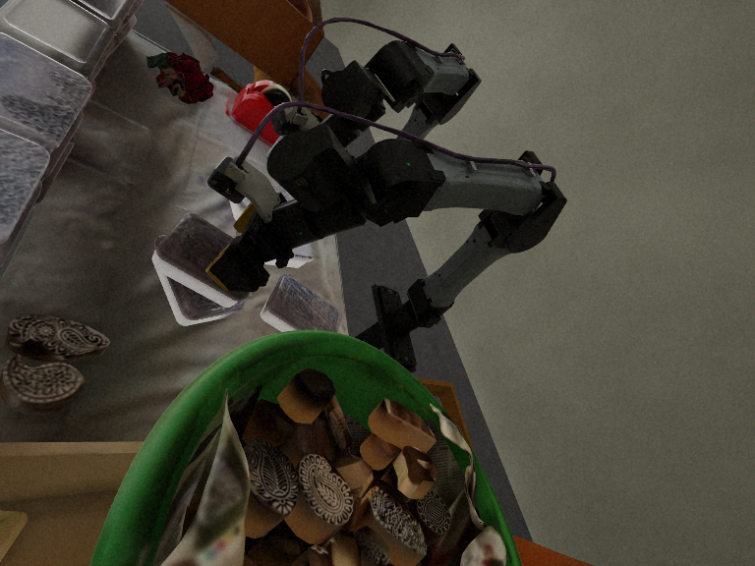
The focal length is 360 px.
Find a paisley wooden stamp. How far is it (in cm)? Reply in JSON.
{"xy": [47, 397], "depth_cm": 34.9}
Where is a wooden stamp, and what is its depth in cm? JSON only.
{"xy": [410, 475], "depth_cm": 38.6}
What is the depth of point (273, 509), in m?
0.257
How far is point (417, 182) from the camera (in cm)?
38.4
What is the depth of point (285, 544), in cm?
26.7
